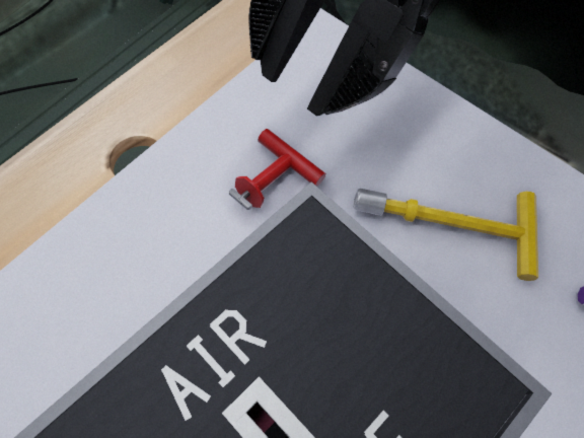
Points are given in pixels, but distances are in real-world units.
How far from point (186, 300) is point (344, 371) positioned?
0.261 feet

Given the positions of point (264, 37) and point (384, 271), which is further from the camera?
point (264, 37)

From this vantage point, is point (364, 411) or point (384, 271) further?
point (384, 271)

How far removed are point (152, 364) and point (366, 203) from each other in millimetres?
243

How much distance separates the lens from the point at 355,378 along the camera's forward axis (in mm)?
223

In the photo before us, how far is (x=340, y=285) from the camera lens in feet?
0.792

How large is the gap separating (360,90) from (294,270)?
0.138 m

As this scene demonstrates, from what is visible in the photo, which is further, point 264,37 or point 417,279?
point 264,37

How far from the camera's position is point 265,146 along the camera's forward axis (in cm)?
44.4

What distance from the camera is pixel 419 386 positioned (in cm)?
22.4

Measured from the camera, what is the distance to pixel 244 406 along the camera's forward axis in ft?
0.703

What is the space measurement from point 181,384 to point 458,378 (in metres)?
0.123

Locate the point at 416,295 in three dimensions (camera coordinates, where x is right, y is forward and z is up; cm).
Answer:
(5.9, 24.2, -3.7)

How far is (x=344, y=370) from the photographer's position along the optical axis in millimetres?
224

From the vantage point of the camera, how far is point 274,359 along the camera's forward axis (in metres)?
0.224

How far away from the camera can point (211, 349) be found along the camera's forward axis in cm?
22.4

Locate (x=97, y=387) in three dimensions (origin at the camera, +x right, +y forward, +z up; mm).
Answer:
(-85, 212, -74)
